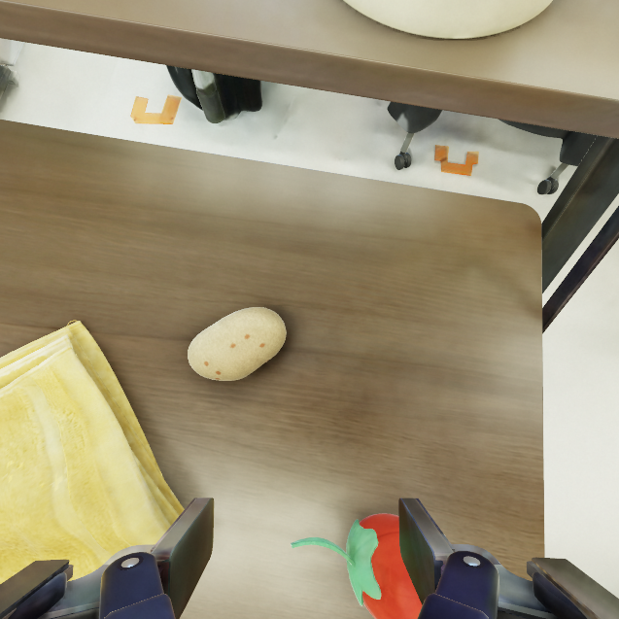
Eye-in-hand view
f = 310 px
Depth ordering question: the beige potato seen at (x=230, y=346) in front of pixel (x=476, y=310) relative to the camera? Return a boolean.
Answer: True
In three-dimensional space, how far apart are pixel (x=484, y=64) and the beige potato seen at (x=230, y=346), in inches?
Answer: 7.0
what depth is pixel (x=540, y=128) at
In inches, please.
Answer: 34.4
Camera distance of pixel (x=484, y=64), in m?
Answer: 0.126
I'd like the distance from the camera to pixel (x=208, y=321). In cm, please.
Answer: 22.9
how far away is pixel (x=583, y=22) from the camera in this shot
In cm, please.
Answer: 13.4
